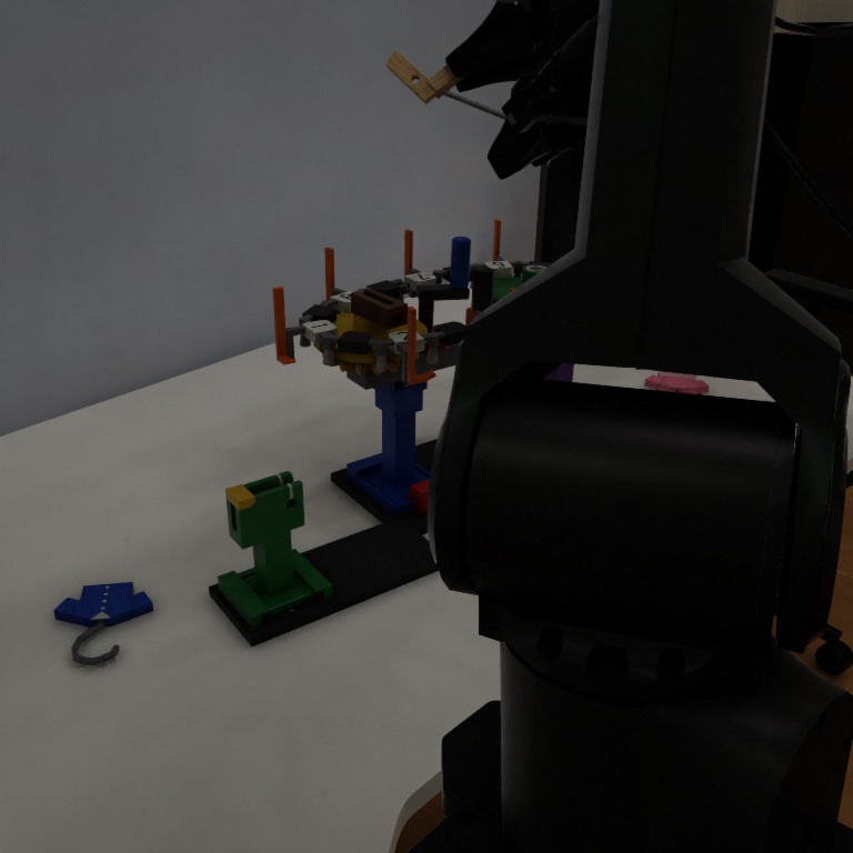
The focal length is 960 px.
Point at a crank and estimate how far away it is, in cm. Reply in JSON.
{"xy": [460, 267], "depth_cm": 73.7}
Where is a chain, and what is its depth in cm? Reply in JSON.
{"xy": [322, 317], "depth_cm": 72.6}
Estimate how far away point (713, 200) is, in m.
0.221
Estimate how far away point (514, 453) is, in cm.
23.3
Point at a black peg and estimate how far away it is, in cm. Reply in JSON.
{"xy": [483, 299], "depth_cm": 77.6}
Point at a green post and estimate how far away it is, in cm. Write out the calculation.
Location: (274, 583)
Edges: (261, 478), (281, 610)
Size in the image = √((281 - 261)² + (610 - 478)²) = 134 px
True size ≈ 9.3 cm
Distance = focal length × true size / size in the image = 960 × 9.3 / 134 = 66.6 cm
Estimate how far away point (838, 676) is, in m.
1.700
